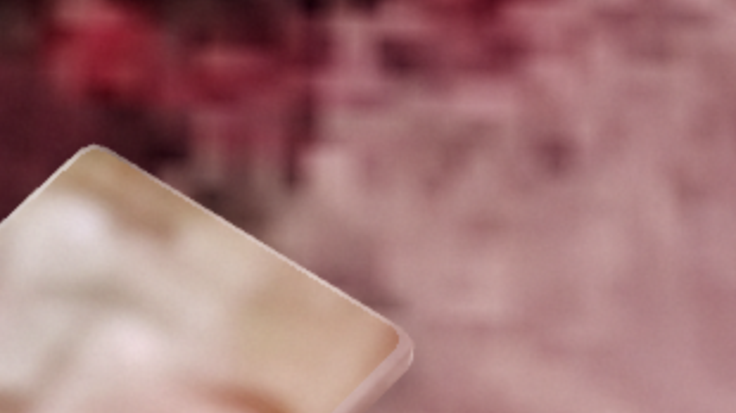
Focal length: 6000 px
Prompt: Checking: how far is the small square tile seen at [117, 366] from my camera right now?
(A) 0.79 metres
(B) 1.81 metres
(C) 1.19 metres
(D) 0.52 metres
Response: C

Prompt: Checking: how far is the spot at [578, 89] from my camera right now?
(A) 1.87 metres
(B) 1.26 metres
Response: B

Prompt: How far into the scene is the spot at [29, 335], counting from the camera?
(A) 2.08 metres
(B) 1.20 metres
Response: B

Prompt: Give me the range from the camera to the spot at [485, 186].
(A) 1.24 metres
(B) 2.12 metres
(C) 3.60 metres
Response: A

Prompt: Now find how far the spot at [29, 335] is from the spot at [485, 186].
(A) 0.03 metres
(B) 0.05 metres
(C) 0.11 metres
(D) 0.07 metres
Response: C

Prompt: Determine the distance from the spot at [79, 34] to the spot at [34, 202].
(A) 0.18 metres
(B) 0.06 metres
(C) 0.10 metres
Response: B

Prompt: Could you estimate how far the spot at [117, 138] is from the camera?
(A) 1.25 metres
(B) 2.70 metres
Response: A

